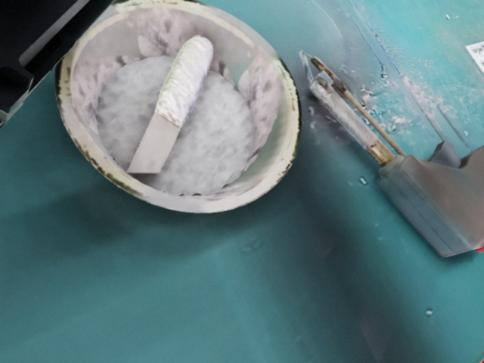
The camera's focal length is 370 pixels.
The depth of the grey soldering gun is 10.0 in.
The distance of the knife near x=184, y=77 from the grey soldering gun near x=445, y=219 is about 7.8 in.
Width-wise, the knife comes in at 0.8 in.
